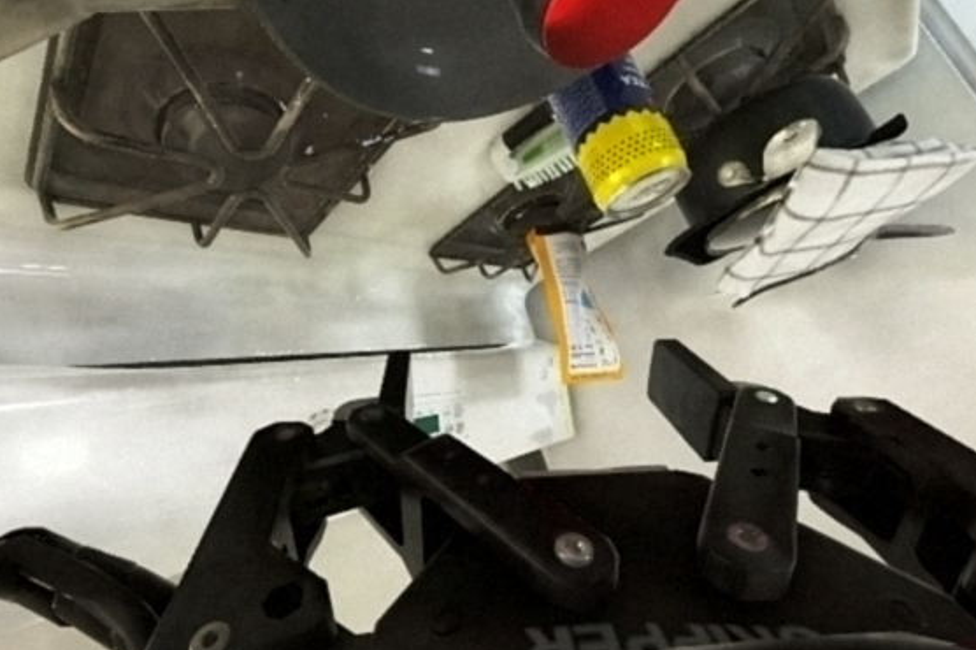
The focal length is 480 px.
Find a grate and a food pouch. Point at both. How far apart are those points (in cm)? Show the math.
Grate: at (104, 213), depth ≈ 32.6 cm
Food pouch: at (567, 260), depth ≈ 54.8 cm
Gap across the image ≈ 37.3 cm
Depth gap = 54.8 - 32.6 = 22.2 cm
Total distance = √(gap across the image² + depth gap²) = √(37.3² + 22.2²) = 43.4 cm
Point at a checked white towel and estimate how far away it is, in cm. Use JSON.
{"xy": [832, 215], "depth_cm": 38.4}
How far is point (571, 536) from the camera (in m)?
0.070
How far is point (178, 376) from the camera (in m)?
0.383
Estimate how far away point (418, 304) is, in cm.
67.0
